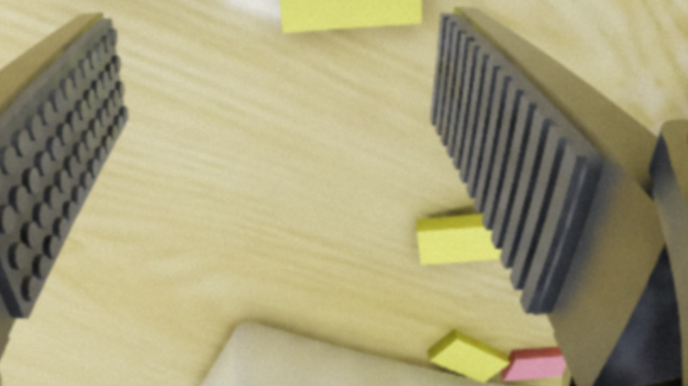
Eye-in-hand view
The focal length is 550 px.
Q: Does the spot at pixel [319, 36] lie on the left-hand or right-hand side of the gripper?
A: It's right for the spot at pixel [319, 36].
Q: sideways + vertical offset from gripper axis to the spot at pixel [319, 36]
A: Shift 1.3 cm right and 1.9 cm down.
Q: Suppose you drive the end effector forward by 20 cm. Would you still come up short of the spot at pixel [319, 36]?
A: no
